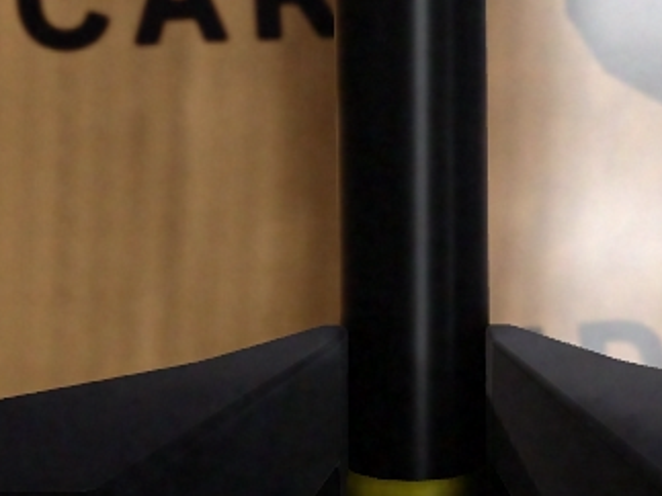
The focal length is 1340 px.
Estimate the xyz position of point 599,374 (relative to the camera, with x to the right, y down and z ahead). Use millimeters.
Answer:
(15, 7, 76)

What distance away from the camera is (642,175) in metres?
0.165

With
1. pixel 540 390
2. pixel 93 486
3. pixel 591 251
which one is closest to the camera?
pixel 93 486

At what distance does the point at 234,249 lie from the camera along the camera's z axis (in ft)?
0.563

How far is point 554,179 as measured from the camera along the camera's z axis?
6.54 inches

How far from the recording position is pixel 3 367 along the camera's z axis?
17.7cm

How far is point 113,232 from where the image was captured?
0.173m

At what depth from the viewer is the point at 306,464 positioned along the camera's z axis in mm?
87

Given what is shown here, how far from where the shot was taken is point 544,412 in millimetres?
72

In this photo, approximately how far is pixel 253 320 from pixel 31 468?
125 millimetres

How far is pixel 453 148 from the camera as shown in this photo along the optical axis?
10.8 cm

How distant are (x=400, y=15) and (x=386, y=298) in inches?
0.90

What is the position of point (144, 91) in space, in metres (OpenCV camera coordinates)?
(-0.023, -0.020, 0.169)

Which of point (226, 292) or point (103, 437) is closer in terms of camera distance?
point (103, 437)

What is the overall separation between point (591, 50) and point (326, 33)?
0.033 metres

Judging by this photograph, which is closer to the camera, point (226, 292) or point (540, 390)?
point (540, 390)

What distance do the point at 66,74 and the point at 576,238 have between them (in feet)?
0.220

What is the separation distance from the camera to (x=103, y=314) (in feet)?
0.573

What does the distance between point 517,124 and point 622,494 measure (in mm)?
118

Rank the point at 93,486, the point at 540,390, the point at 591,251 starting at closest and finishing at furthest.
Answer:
the point at 93,486 → the point at 540,390 → the point at 591,251

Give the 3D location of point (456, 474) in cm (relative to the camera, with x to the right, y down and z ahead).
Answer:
(1.0, 1.9, 11.1)

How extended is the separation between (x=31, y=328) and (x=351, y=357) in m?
0.075

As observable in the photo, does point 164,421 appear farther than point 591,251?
No
